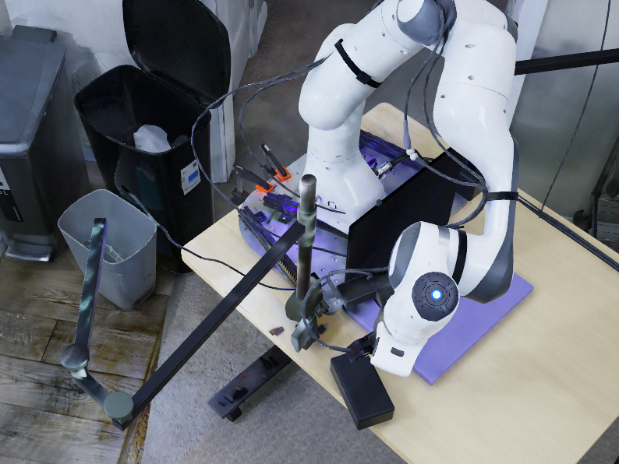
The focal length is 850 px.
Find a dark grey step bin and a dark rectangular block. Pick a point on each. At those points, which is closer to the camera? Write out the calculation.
Dark grey step bin: at (36, 183), depth: about 244.2 cm
Dark rectangular block: at (369, 404), depth: about 160.8 cm
Comparison: 160.8 < 244.2
Answer: dark rectangular block
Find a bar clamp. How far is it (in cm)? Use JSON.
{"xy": [236, 168], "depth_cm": 198.8}
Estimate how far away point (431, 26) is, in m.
1.321
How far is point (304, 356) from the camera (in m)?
1.729
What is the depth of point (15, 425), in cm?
245.6
